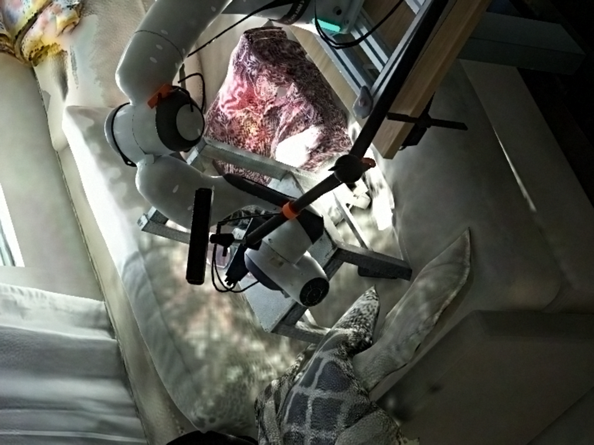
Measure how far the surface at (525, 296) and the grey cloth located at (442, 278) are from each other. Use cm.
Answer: 19 cm
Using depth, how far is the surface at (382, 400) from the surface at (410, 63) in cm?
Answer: 100 cm
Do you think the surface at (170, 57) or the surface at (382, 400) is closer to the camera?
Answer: the surface at (170, 57)
